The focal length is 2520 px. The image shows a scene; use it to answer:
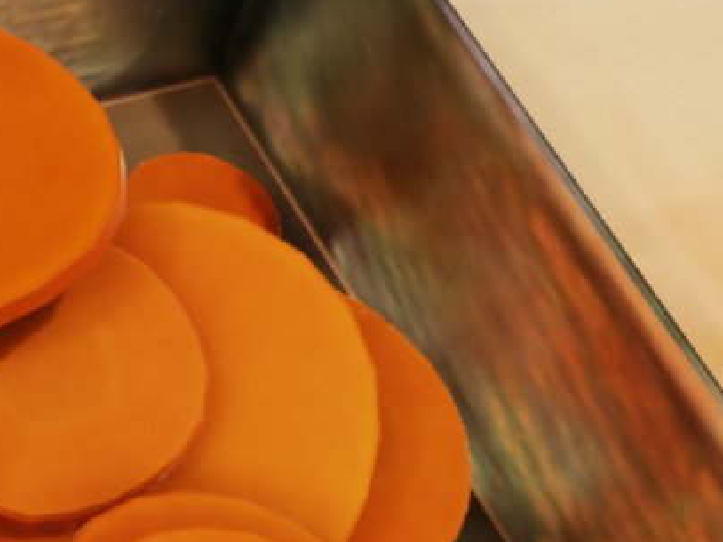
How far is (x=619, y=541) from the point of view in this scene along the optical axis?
0.931ft

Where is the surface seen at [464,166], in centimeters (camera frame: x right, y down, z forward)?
(1.2, -1.2, 29.1)

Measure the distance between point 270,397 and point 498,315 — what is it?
0.125 ft

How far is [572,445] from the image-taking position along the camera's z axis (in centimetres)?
28.7

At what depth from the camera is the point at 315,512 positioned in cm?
26.2

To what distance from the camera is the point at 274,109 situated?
32.3cm

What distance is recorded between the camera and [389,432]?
0.917 ft

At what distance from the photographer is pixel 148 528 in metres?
0.248

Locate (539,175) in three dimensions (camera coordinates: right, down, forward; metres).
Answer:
(0.020, -0.011, 0.279)

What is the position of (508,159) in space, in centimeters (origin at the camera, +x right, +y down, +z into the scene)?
(1.6, -1.3, 28.3)

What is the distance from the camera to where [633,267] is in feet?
0.889

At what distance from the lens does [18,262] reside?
9.76 inches

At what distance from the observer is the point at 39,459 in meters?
0.253
